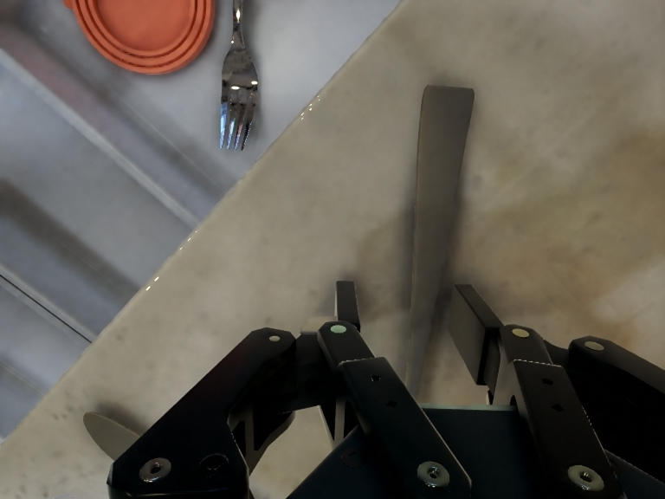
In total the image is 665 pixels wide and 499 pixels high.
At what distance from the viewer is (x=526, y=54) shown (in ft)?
0.469

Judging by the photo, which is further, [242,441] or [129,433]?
[129,433]

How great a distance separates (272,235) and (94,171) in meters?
0.223

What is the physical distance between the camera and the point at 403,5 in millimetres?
139

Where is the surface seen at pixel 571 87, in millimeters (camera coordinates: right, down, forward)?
(83, -57, 146)

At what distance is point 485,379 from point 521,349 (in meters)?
0.025

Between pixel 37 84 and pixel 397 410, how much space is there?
28.6 centimetres

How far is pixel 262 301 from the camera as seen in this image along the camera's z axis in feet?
0.561

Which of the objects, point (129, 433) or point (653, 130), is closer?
point (653, 130)

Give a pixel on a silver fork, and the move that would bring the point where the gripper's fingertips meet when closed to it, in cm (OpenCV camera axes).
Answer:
[240, 60], offset (-9.0, -15.1, 11.3)

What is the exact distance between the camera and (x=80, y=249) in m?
0.333

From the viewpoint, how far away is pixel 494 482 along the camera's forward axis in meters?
0.076

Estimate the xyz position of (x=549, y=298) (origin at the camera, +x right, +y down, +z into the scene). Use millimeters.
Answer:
(88, 20, 169)

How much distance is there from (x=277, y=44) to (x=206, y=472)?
0.280 m

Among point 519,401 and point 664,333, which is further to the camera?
point 664,333

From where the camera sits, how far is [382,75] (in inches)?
5.72

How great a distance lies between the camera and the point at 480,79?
0.477 feet

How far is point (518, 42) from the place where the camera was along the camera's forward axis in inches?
5.59
